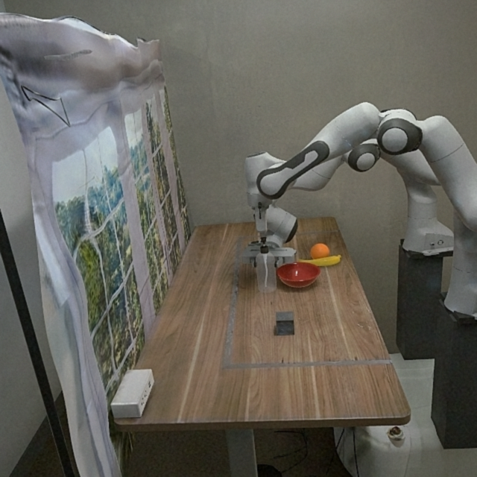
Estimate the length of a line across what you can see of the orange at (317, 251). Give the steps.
Real size ≈ 7.4 cm
Edges: (310, 251), (329, 251)
Size in the image = 329 - 310 = 19 px
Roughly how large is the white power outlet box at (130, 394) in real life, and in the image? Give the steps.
Real size ≈ 14.2 cm
Edges: (122, 418), (141, 369)
Size in the image = √((141 - 122)² + (418 - 369)²) = 53 px
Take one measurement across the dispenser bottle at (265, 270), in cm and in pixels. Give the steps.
Real size ≈ 21.1 cm
Edges: (263, 237), (267, 292)
Size in the image = √((267 - 263)² + (292 - 237)²) = 55 px
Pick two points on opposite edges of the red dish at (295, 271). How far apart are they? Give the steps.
Real size ≈ 15.5 cm
Edges: (276, 275), (318, 275)
Size in the image = 318 - 276 = 42 px
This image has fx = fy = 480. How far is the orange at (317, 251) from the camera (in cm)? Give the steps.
Depth = focal length × real size / size in the image = 480 × 7.4 / 19 = 186.9 cm
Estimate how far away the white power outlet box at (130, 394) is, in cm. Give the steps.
Depth = focal length × real size / size in the image = 480 × 14.2 / 53 = 128.6 cm
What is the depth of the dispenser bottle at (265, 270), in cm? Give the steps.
Depth = focal length × real size / size in the image = 480 × 21.1 / 55 = 184.1 cm
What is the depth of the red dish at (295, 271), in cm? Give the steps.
Depth = focal length × real size / size in the image = 480 × 15.5 / 42 = 177.1 cm
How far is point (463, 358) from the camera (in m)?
1.533
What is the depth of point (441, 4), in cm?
213.5
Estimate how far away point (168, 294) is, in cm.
183.8
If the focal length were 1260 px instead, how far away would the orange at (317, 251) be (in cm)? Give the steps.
Depth = focal length × real size / size in the image = 1260 × 7.4 / 19 = 490.7 cm
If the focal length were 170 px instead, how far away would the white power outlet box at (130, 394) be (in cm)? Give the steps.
Depth = focal length × real size / size in the image = 170 × 14.2 / 53 = 45.5 cm
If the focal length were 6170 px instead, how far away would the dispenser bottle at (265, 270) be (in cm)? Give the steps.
Depth = focal length × real size / size in the image = 6170 × 21.1 / 55 = 2367.0 cm
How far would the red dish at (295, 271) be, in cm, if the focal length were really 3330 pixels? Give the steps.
Depth = focal length × real size / size in the image = 3330 × 15.5 / 42 = 1228.9 cm
